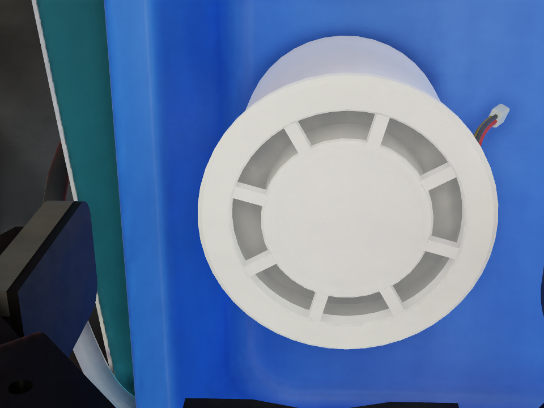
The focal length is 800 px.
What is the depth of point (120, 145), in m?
0.177
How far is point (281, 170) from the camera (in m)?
0.148
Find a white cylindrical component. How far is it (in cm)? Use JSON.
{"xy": [373, 239], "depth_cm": 15.3}
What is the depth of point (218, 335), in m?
0.219
